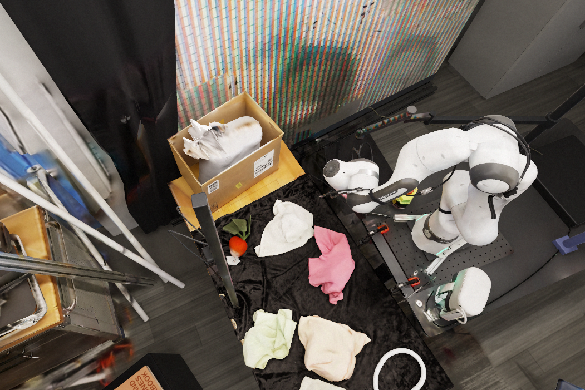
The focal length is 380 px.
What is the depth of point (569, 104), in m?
1.335
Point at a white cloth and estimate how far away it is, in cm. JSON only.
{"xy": [294, 218], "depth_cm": 154.1}
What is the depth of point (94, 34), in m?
1.114
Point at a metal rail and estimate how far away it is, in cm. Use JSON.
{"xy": [3, 260], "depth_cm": 112.8}
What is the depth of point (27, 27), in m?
1.041
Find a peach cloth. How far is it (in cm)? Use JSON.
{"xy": [324, 348], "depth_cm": 133.2}
